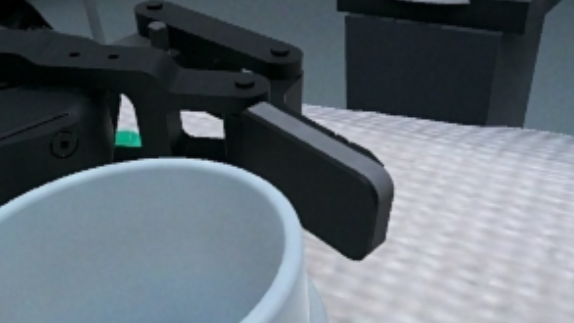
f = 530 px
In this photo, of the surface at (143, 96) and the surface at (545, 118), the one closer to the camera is the surface at (143, 96).
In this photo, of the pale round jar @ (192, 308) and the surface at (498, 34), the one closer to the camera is the pale round jar @ (192, 308).
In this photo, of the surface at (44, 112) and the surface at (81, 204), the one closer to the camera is the surface at (81, 204).
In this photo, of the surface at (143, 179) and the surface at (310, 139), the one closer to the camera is the surface at (143, 179).
